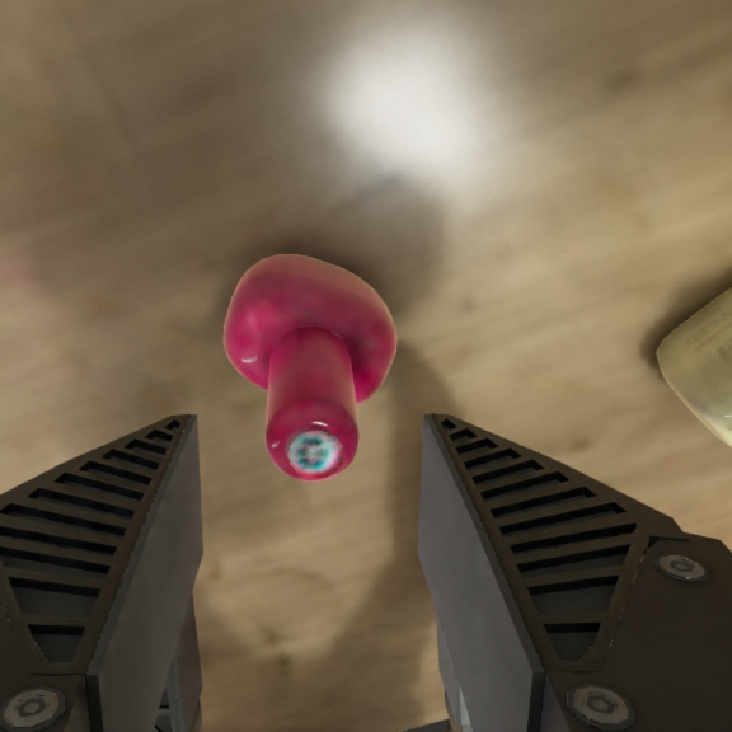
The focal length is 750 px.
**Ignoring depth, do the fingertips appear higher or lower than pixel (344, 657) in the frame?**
higher

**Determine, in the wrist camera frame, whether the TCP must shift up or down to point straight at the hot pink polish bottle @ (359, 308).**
up

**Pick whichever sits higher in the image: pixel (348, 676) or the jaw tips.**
the jaw tips

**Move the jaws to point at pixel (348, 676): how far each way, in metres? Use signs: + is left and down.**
[-0.014, 0.119]

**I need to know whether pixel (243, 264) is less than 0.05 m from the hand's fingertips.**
no

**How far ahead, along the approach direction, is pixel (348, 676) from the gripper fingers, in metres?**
0.096

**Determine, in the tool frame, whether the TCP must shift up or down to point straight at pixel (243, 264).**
up

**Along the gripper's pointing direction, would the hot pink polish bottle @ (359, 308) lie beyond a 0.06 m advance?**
no

